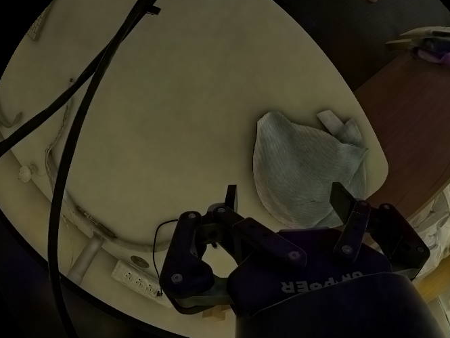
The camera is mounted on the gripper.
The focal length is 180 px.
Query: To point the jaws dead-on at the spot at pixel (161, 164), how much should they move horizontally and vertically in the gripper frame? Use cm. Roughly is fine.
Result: left 18 / down 2
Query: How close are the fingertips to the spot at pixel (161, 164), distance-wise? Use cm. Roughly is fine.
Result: 22
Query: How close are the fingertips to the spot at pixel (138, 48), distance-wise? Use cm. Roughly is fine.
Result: 28
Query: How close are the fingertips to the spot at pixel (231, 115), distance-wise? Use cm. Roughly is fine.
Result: 14
